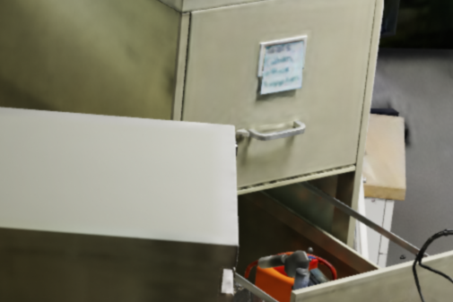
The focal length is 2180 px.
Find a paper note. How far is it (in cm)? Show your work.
Pixel: (276, 68)
Edges: (281, 91), (282, 44)
Size in pixels = sqrt((282 - 281)^2 + (91 - 44)^2) = 47 px
Actual size: about 7.5 cm
Distance = focal length * actual size / size in pixels = 2180 * 7.5 / 47 = 347.9 cm
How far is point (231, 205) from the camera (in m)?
2.692
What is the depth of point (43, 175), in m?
2.736
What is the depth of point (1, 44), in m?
3.610
